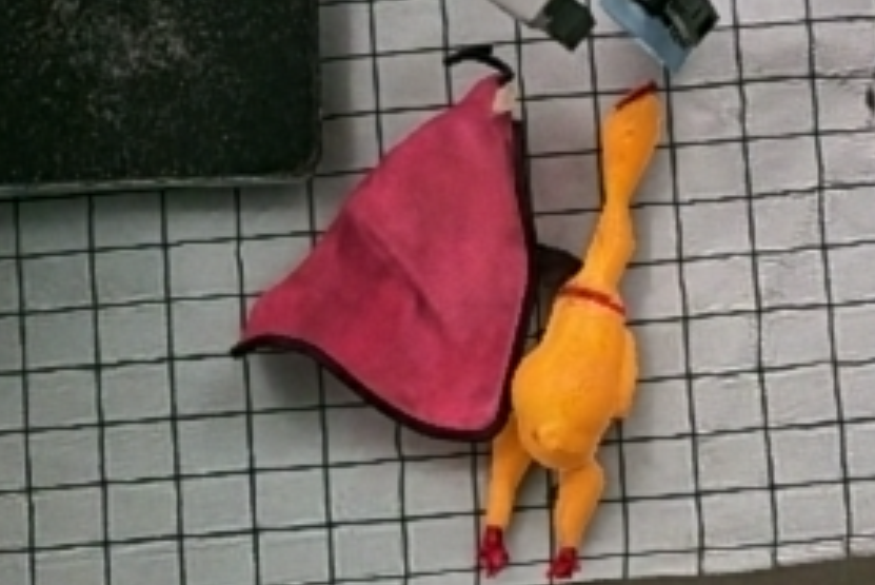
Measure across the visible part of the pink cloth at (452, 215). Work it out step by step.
Physical span ~ 22.1 cm
Edges: (363, 398), (514, 89)
Span in pixels = sqrt((514 - 363)**2 + (398 - 89)**2) = 344 px
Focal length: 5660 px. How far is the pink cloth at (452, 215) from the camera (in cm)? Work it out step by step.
Depth = focal length * physical span / span in pixels = 5660 * 22.1 / 344 = 363.6 cm
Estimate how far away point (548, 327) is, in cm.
366.0
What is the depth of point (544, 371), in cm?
361.5
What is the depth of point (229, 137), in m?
3.705
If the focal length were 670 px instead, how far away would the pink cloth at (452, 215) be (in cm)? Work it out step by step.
Depth = focal length * physical span / span in pixels = 670 * 22.1 / 344 = 43.0 cm
